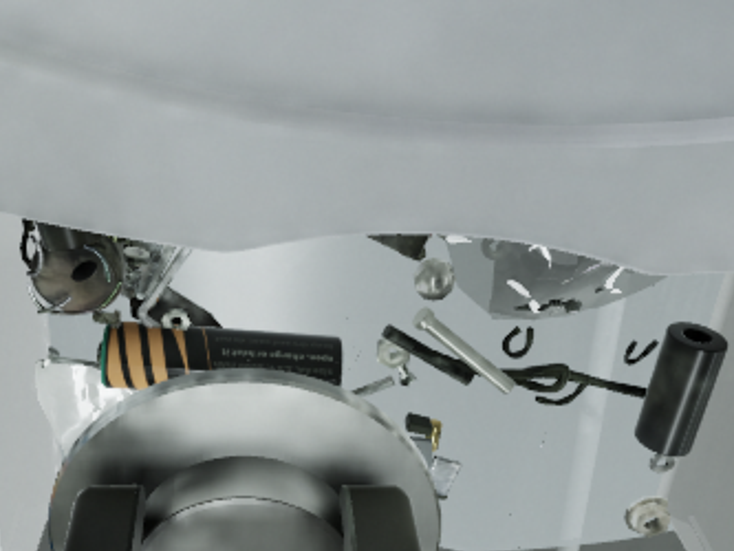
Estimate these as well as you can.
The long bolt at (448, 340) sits 186 millimeters from the camera.
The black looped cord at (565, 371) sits 199 millimeters from the camera.
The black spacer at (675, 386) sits 196 millimeters from the camera.
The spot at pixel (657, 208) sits 120 millimeters from the camera.
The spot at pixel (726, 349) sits 194 millimeters from the camera.
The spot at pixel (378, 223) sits 117 millimeters from the camera.
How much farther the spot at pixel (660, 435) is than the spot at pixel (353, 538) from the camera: 115 millimeters.
